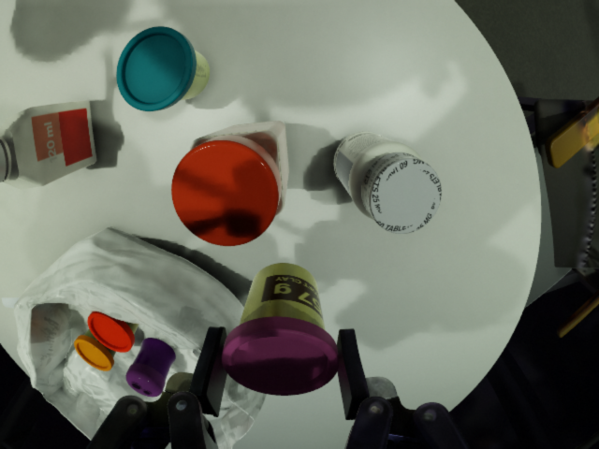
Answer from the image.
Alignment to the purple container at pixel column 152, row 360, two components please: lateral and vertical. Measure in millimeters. Just 152mm left and 142mm down.
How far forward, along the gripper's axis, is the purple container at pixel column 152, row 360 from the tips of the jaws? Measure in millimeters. Approx. 71mm.
